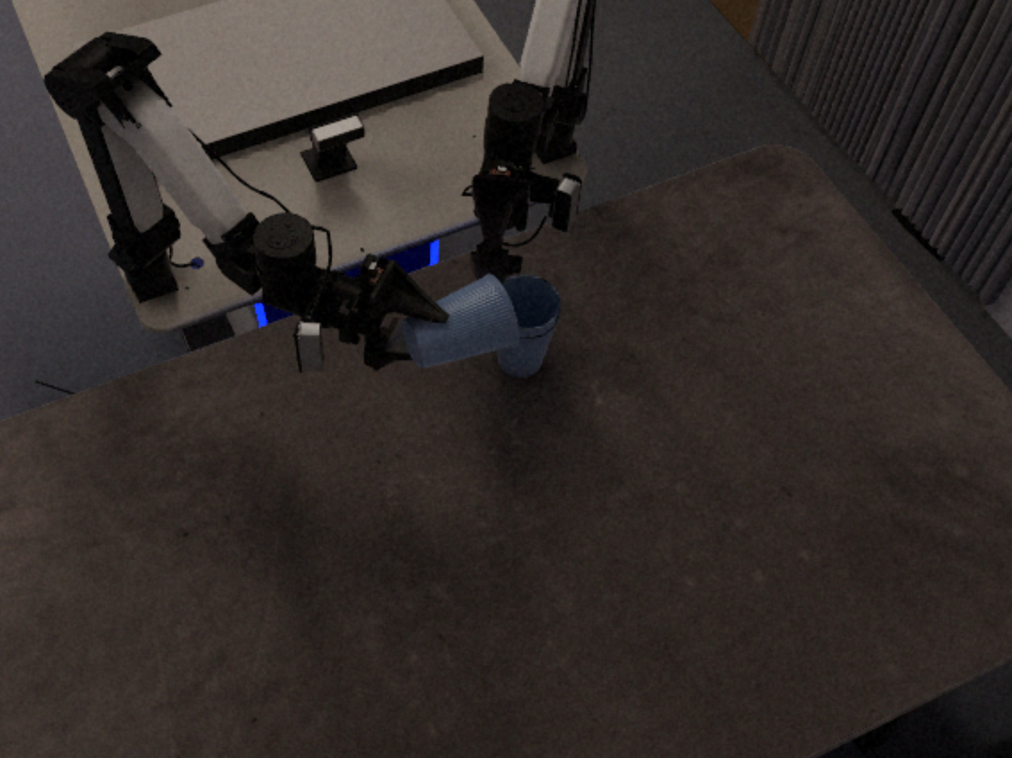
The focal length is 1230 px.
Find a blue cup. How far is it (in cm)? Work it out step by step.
Pixel: (482, 316)
Edge pixels: (410, 355), (512, 305)
Size in the image = sqrt((512 - 410)^2 + (355 - 305)^2) = 114 px
Actual size: about 12.2 cm
Distance = focal length * actual size / size in the image = 1230 * 12.2 / 114 = 131.6 cm
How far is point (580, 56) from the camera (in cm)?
160.3
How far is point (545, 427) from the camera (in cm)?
152.9
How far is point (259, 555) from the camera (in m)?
1.436
